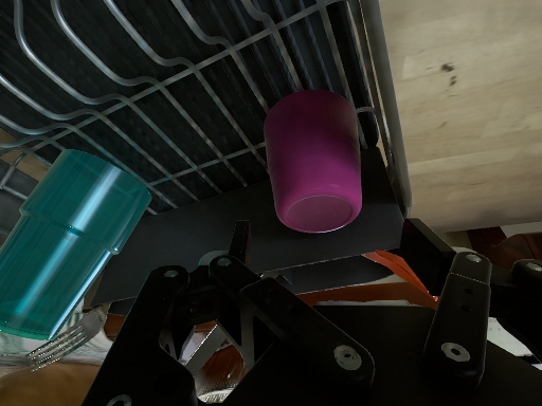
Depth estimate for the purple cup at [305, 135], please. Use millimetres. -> 200
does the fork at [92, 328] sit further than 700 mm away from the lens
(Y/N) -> N
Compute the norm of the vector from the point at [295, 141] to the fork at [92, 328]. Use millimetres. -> 270
